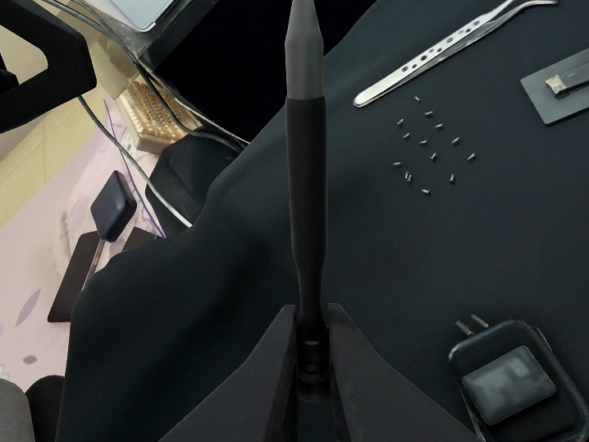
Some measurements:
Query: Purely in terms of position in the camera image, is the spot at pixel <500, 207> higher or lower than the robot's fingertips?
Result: The spot at pixel <500, 207> is higher in the camera image.
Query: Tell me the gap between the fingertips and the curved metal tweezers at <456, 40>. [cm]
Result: The gap between the jaw tips and the curved metal tweezers at <456, 40> is about 21cm.
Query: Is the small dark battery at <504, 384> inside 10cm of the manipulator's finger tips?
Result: Yes.
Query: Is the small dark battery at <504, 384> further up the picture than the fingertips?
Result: No.
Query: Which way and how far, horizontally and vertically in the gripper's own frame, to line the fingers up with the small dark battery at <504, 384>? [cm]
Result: To line the gripper up with the small dark battery at <504, 384> in its own frame, it should move 7cm right and 4cm down.
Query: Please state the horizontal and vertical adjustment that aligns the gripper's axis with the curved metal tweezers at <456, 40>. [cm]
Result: To line the gripper up with the curved metal tweezers at <456, 40> in its own frame, it should move 9cm right and 5cm up.
